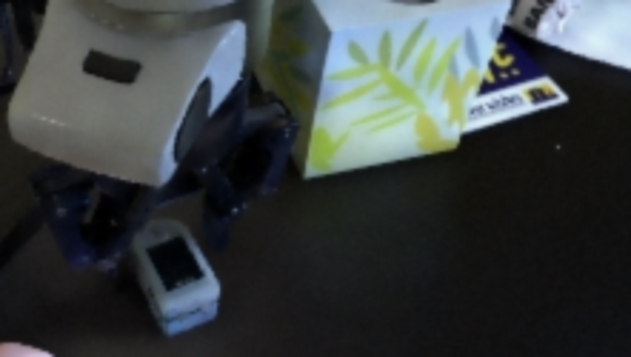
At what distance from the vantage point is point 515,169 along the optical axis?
611 millimetres

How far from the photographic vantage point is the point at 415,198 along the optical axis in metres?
0.58

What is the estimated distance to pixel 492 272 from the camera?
1.813 ft

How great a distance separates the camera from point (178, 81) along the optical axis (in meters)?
0.30

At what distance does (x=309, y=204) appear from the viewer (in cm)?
56.8

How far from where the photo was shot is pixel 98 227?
0.44 meters

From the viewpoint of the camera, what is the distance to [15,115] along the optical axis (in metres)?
0.29

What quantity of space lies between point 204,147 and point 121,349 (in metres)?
0.17

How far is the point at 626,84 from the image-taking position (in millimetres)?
681

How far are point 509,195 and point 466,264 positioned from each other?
68mm

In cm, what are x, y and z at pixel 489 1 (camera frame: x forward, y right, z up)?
(51.4, 9.9, 10.3)

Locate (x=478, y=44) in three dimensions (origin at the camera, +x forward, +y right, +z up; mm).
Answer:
(536, 96, 81)

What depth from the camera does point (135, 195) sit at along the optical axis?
0.42m

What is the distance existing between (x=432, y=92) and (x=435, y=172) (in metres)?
0.07

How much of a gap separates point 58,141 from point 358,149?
0.31 meters

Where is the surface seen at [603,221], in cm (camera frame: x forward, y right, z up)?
(59.1, 18.5, -2.8)
